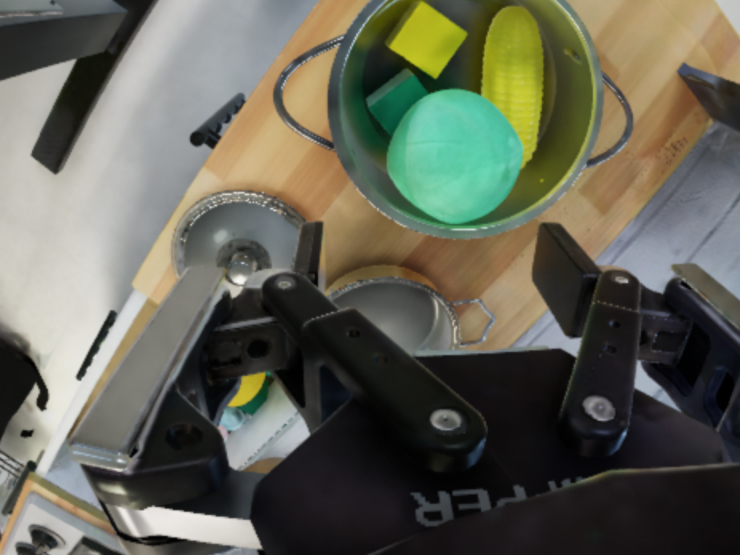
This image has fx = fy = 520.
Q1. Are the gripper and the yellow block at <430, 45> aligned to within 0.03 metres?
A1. no

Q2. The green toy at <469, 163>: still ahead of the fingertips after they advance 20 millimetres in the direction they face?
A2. yes

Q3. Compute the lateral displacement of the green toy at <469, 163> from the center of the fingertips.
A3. right by 25 millimetres

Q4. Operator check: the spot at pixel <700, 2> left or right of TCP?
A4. right

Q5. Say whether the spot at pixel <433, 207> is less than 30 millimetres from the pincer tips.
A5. no

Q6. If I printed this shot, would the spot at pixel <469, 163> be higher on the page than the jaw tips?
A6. yes

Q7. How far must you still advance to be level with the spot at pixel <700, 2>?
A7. 140 millimetres

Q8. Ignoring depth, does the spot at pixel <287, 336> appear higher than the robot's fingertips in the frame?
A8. no

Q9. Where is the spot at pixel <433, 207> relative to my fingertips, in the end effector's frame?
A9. right by 11 millimetres, down by 14 millimetres and forward by 60 millimetres

